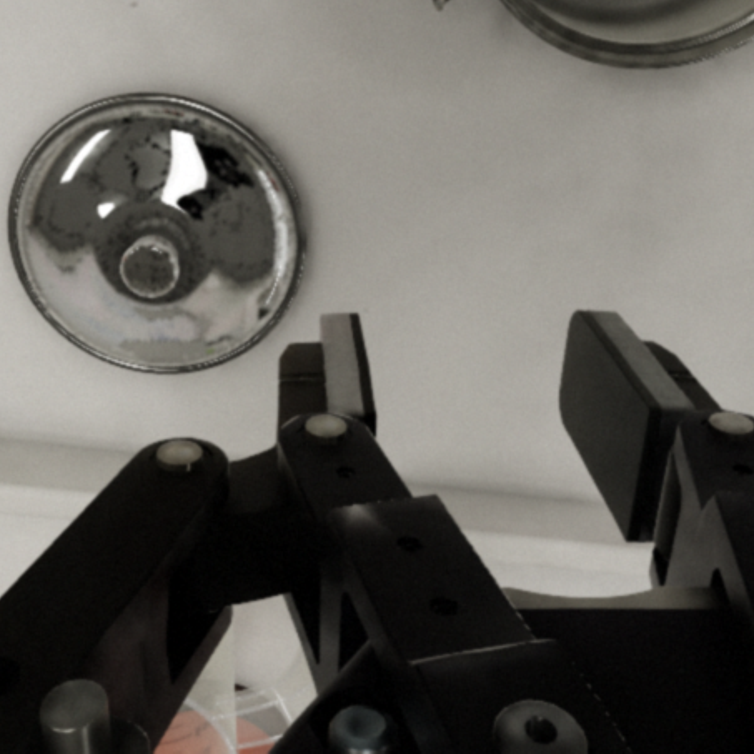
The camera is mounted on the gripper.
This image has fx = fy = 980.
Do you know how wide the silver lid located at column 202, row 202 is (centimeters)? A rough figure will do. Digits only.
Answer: 9
